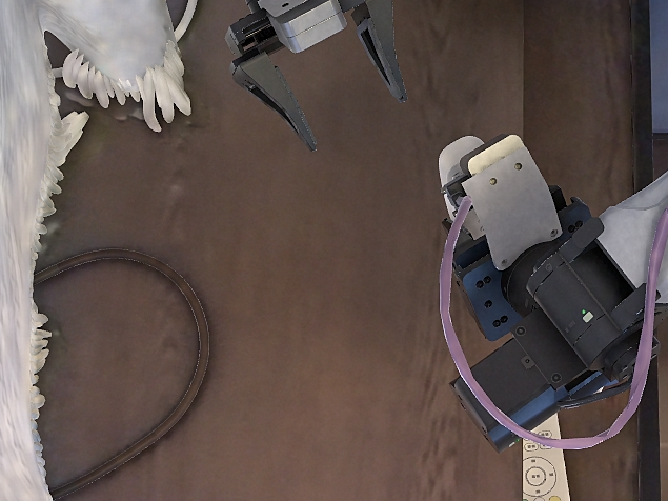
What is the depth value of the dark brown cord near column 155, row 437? 1.45 metres
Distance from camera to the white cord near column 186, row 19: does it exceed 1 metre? Yes
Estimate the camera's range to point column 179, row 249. 1.51 metres
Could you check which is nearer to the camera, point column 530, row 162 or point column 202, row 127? Point column 530, row 162
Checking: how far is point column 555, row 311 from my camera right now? 1.17 metres
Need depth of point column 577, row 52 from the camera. 1.70 metres
